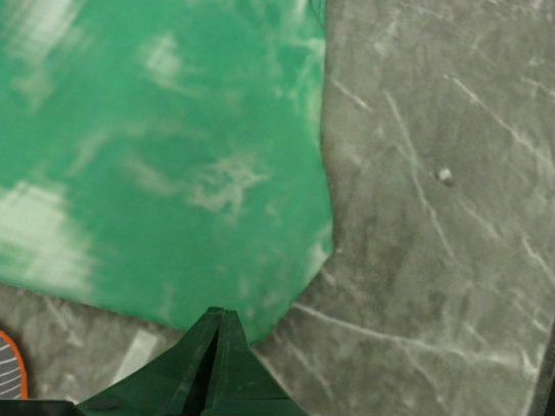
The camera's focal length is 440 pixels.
<question>Is point [229, 394] nearer to the camera than point [113, 38], or the other way round?</question>
<answer>point [229, 394]</answer>
<question>What is the distance between the camera and point [493, 399]?</question>
<answer>around 20.2 cm</answer>
<question>Verify: point [517, 157] has smaller depth from the camera than point [0, 258].</question>
<answer>no</answer>
<question>Out of point [125, 144] and point [431, 74], which is closer in?</question>
<answer>point [125, 144]</answer>
<question>Judging from the image, how far is point [113, 38] from point [229, 394]?</question>
<answer>around 20.7 cm</answer>
<question>How long would a straight line from point [0, 258] to point [493, 399] be?</question>
<answer>around 23.4 cm</answer>
